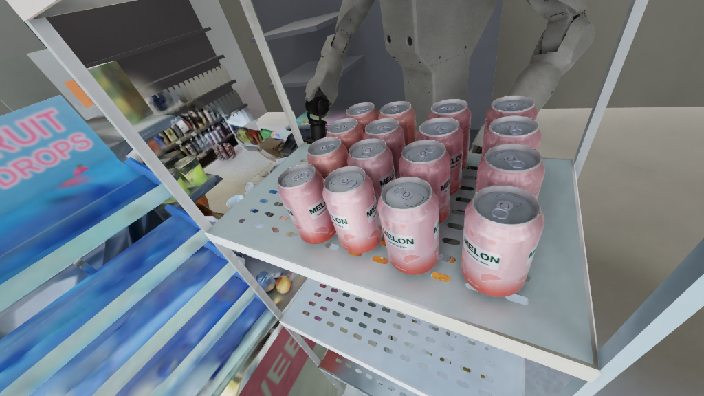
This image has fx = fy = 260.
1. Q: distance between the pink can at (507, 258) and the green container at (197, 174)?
The distance is about 1.301m.
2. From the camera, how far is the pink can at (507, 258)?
I'd estimate 0.236m.
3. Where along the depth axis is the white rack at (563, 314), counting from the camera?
Somewhere near 0.260m.
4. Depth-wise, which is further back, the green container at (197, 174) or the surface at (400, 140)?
The more distant is the green container at (197, 174).
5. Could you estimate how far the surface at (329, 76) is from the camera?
Roughly 0.984m from the viewpoint.
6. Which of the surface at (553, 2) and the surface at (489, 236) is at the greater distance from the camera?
It's the surface at (553, 2).
